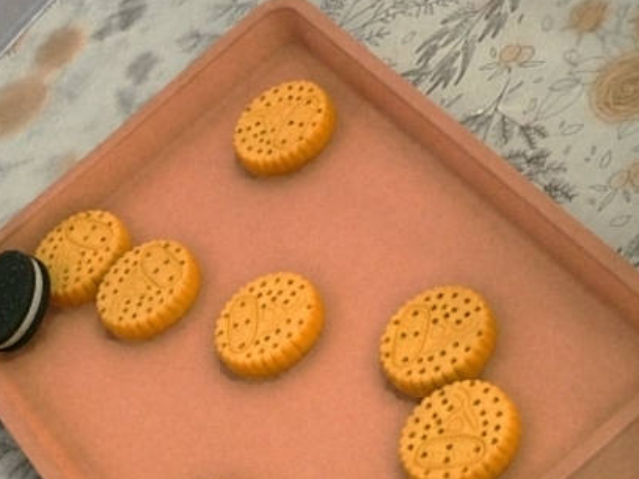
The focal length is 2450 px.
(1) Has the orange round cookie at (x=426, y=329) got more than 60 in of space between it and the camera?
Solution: no
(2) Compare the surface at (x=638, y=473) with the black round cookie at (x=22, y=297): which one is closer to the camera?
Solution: I'd say the surface at (x=638, y=473).
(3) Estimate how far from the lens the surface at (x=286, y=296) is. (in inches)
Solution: I'd say 40.7 in.
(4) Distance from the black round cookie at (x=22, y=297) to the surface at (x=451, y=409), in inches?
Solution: About 9.4 in apart.
